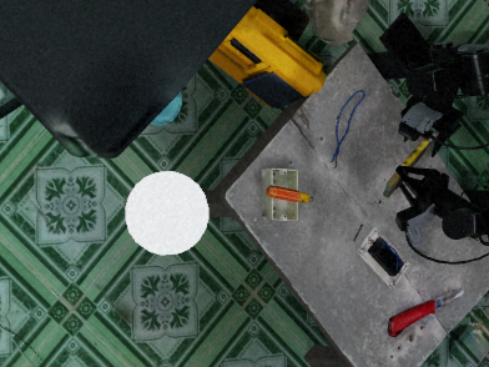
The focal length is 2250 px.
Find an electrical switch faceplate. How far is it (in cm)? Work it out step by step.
Pixel: (389, 264)
Endpoints: (371, 268), (394, 247)
Apparent size = sqrt((394 - 371)**2 + (268 - 247)**2) = 31 px
Real size ~ 6.4 cm
Depth = focal length * real size / apparent size = 2250 * 6.4 / 31 = 464.5 cm
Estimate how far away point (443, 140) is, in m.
4.39
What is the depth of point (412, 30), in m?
4.65
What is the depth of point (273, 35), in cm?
443.7
